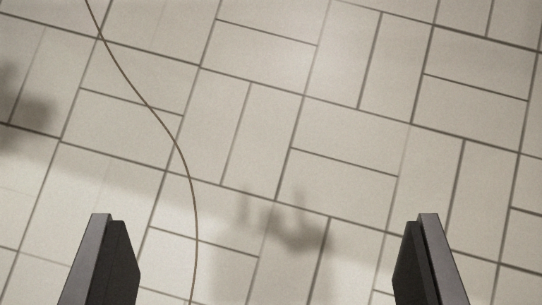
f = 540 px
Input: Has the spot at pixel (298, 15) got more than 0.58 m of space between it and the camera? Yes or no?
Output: yes
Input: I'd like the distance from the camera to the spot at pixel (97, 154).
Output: 0.955 m
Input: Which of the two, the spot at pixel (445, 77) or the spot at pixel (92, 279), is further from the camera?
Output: the spot at pixel (445, 77)
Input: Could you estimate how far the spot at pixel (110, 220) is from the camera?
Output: 0.117 m
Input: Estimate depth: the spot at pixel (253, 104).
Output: 0.977 m
